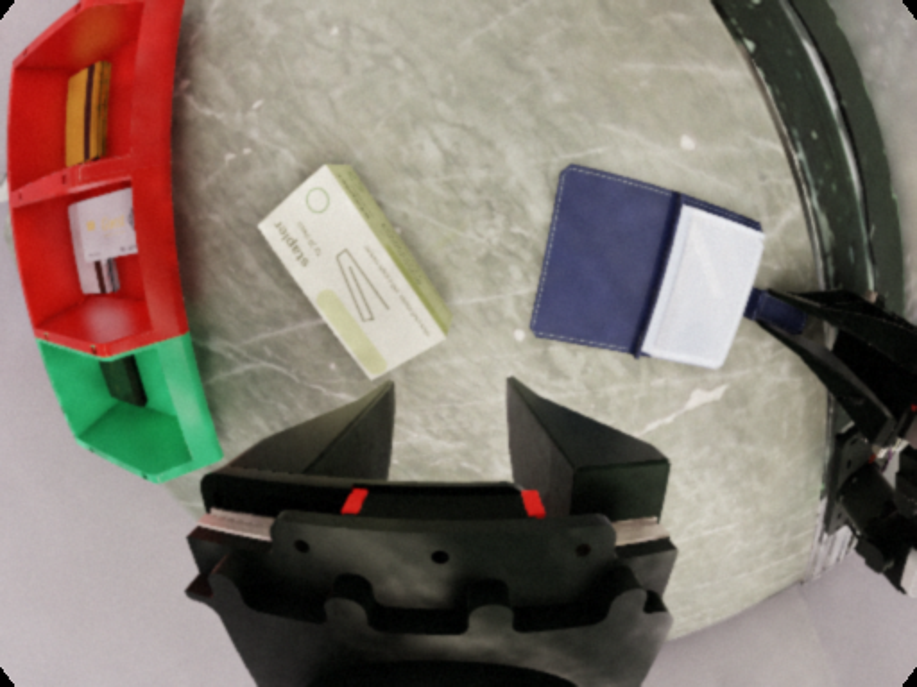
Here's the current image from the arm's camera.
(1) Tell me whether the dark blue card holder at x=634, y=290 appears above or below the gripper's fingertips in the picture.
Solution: The dark blue card holder at x=634, y=290 appears above the gripper's fingertips in the picture.
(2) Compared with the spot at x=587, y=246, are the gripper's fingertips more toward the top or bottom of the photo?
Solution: The gripper's fingertips are nearer the bottom of the photo than the spot at x=587, y=246.
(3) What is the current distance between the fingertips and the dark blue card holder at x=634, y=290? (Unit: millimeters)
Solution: The fingertips are 144 millimetres from the dark blue card holder at x=634, y=290.
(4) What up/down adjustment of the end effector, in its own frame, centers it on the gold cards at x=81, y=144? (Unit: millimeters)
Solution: You need 187 millimetres up.
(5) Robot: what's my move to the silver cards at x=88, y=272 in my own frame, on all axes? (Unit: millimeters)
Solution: I'd say 334 millimetres to the left, 77 millimetres up and 101 millimetres forward.
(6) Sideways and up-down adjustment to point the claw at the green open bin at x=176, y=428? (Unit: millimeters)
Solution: Go 265 millimetres to the left and 75 millimetres down.
